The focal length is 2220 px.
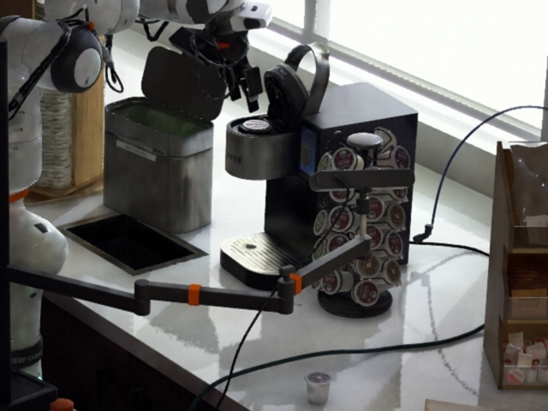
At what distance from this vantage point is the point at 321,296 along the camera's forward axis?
4265 mm

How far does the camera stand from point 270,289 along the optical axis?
431.8cm

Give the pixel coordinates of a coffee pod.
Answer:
(371, 290)

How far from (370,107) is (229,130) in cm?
28.4

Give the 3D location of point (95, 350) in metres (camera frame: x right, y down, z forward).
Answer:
(-0.343, 0.279, 4.260)

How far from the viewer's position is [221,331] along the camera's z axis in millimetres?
4149

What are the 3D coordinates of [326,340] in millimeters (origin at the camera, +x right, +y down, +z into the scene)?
(98, 251, 4132)

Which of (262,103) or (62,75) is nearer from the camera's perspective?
(62,75)

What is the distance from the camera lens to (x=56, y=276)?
11.578 ft

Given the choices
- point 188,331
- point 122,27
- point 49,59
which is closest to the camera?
point 49,59

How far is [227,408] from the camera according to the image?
3920 millimetres

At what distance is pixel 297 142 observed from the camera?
4318 millimetres

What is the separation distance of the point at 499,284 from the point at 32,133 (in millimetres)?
874

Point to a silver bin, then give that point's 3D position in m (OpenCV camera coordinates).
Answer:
[159,143], at (-0.233, -0.126, 4.512)

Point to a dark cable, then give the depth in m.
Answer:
(471, 332), 4.167 m

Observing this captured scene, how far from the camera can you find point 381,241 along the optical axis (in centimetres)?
415.6

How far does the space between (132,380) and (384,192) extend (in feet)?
1.942

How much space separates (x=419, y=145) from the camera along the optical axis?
4968 mm

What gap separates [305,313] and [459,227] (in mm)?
558

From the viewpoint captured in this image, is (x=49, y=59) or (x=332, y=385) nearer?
(x=49, y=59)
